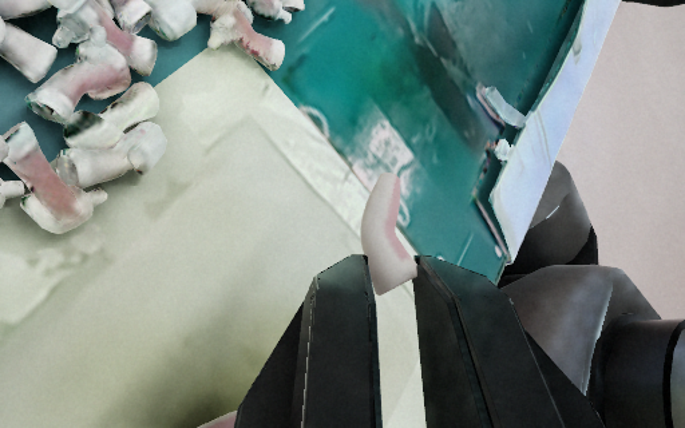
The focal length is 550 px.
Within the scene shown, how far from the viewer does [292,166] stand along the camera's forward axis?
0.16 meters

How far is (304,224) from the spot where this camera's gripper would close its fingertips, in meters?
0.06

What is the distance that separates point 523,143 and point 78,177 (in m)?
0.18

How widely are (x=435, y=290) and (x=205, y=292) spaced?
0.08 metres

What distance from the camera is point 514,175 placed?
231mm

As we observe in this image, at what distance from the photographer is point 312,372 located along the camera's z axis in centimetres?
6.0

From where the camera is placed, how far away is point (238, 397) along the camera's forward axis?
14.0 cm

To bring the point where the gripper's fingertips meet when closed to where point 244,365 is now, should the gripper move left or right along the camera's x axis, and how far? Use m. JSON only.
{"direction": "left", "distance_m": 0.034}

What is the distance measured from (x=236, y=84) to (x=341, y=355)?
0.11m

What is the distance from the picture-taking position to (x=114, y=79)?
0.417 ft

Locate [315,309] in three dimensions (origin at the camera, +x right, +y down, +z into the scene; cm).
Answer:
(-0.3, 1.2, 6.9)

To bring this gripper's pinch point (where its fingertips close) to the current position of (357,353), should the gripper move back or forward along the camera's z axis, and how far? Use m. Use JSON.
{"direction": "back", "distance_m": 0.041}

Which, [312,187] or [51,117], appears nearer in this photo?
[51,117]

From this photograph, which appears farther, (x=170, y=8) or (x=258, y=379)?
(x=170, y=8)

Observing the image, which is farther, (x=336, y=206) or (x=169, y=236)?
(x=336, y=206)

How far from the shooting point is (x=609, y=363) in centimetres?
24.7

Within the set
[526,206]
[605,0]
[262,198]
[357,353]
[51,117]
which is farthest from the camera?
[605,0]

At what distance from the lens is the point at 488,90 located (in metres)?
0.23

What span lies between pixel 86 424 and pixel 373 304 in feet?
0.26

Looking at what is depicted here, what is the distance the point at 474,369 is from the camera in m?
0.06

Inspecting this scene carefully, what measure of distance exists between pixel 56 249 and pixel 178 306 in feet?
0.10

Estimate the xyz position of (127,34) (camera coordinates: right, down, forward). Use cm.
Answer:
(-5.1, -4.3, 13.1)

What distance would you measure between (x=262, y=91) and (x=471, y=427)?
12.5 cm

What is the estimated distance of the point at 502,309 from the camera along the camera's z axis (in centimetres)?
7.0

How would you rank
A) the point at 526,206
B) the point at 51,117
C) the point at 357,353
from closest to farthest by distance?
the point at 357,353
the point at 51,117
the point at 526,206

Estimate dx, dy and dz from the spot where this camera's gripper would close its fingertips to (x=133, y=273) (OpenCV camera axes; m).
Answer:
(-0.057, 0.004, 0.024)

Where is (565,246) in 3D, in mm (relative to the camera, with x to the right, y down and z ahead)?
(140, 21, 347)
